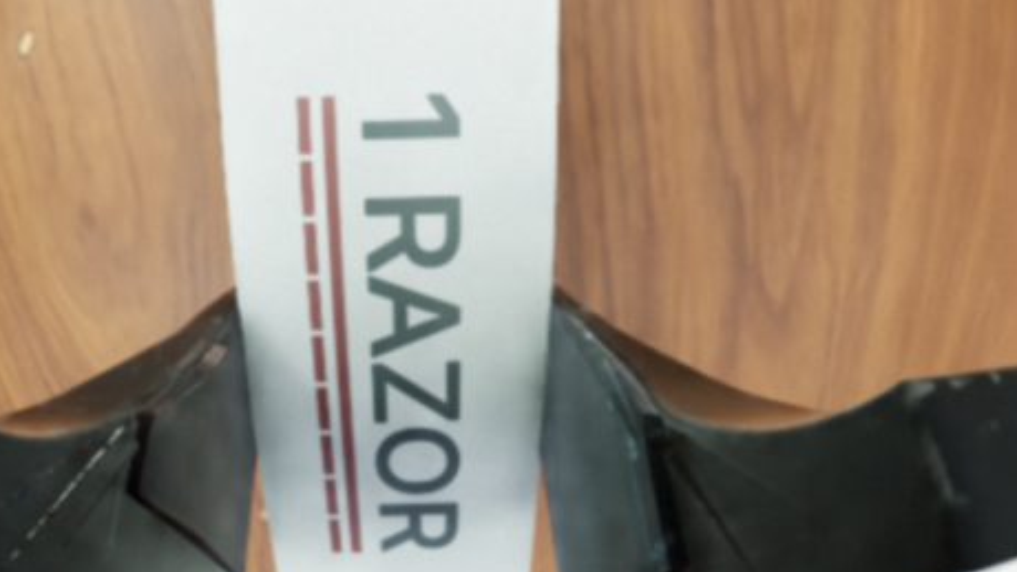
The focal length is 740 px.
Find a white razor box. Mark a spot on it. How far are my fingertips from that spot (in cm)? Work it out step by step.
Where the fingertips would meet: pixel (394, 273), depth ≈ 14.6 cm
White razor box: pixel (390, 486), depth ≈ 14.0 cm
Forward = object depth - fingertip depth = 14.0 - 14.6 = -0.6 cm
Right of the fingertips ≈ -0.1 cm
Down from the fingertips ≈ 4.2 cm
Distance = sqrt(forward^2 + right^2 + down^2) = sqrt((-0.6)^2 + (-0.1)^2 + 4.2^2) = 4.2 cm
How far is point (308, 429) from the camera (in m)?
0.136
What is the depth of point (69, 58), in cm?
18.0
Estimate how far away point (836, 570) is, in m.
0.042
